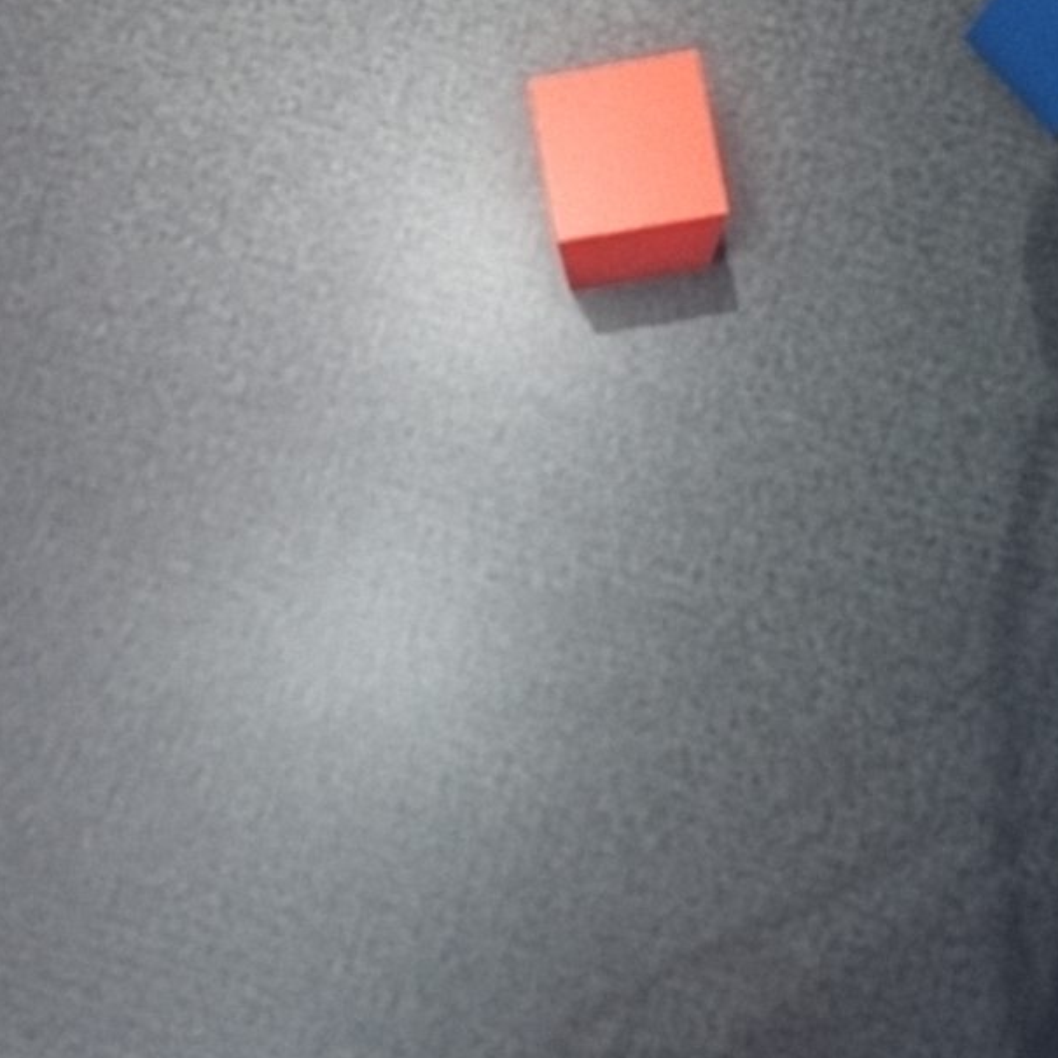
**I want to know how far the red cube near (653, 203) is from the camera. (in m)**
0.127 metres.

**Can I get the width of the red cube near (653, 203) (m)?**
0.030 metres.

